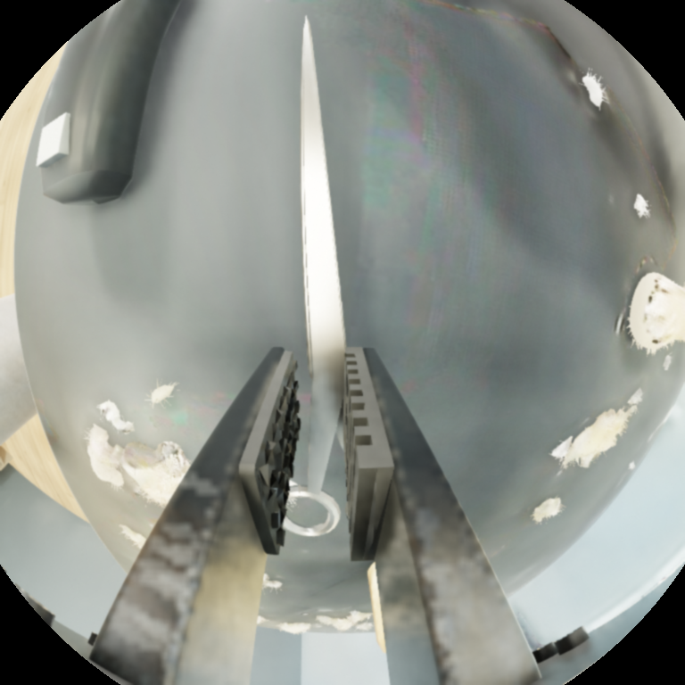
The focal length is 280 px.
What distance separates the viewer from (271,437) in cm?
3.8

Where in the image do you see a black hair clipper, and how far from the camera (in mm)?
[102,147], 48 mm

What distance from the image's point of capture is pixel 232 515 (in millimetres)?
25

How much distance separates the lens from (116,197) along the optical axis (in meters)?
0.073

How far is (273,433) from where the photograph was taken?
0.129ft

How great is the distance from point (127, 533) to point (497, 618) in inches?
10.26

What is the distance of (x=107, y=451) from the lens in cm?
10.8

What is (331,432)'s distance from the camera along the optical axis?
7.2cm

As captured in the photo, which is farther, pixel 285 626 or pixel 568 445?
pixel 285 626

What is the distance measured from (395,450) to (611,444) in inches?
8.41

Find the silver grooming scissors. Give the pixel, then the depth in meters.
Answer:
[322, 370], 0.066 meters

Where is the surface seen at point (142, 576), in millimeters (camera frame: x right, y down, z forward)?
(-17, 19, 13)

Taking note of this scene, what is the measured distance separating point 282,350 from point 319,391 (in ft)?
0.045

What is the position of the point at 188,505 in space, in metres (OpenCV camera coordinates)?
(-0.015, 0.016, 0.022)

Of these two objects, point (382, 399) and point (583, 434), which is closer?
point (382, 399)

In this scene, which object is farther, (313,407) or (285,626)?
(285,626)

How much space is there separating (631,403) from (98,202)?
33.0 centimetres

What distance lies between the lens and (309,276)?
0.059m

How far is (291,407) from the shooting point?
56mm
